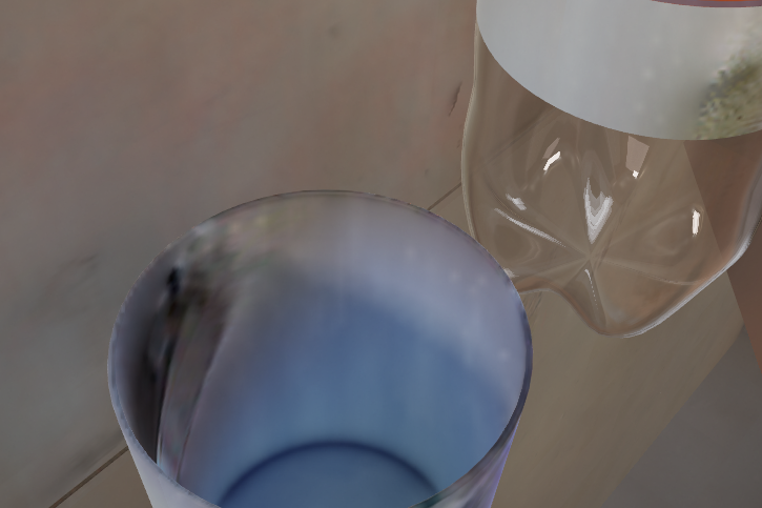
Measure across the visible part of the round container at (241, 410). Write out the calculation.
Physical size ≈ 8.8 cm
Edges: (111, 398), (526, 398)
Size in pixels = 526 - 111 = 415 px
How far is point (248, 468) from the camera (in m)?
0.307
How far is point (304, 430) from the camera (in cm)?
31.0
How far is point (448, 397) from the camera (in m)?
0.280
